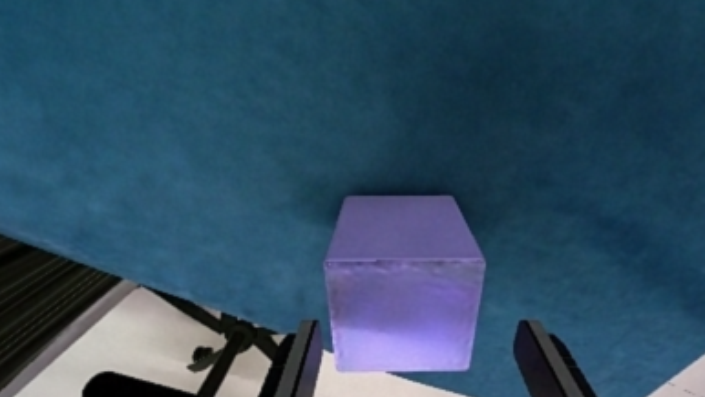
Along its own axes, the gripper should go toward the purple cube at x=413, y=251 by 0.002 m left and 0.032 m up.
Along its own axes, the gripper should go toward the spot at pixel x=313, y=13 by 0.051 m left and 0.128 m up.
Along its own axes, the gripper should go toward the spot at pixel x=218, y=112 by 0.110 m left and 0.081 m up.
Along its own axes, the gripper should go toward the spot at pixel x=327, y=121 by 0.048 m left and 0.076 m up.
Only counting the approach direction, the purple cube at x=413, y=251 is forward of the fingertip plane by 0.011 m.
The camera is separated from the spot at pixel x=327, y=121 by 0.174 m.
